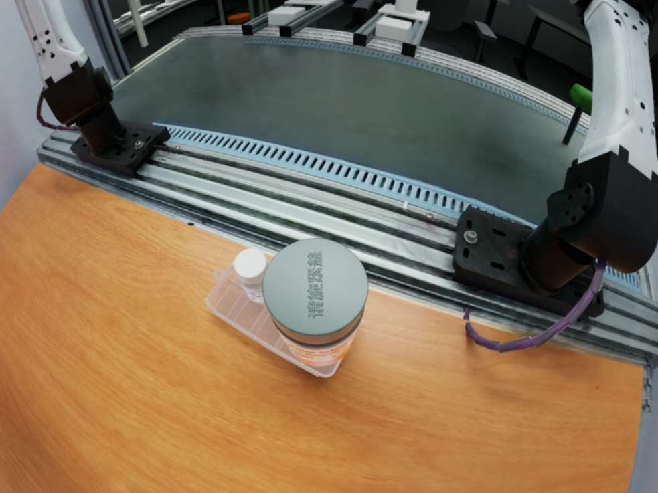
Q: Along the viewing direction, how far away is the surface at <420, 203>?
A: ~32.8 centimetres.
Q: Depth reading at the surface at <167, 154>?
A: ~36.6 centimetres.
Q: How far is the surface at <495, 399> from where the picture was taken?
A: ~21.6 centimetres.
Q: For the surface at <331, 471> and the surface at <401, 372>, which is farther from the camera?
A: The surface at <401, 372>.
Q: Looking at this photo, what's the depth of the surface at <260, 433>?
A: ~20.5 centimetres.
Q: Distance between the surface at <167, 154> and the surface at <495, 399> please
A: ~49.4 centimetres.
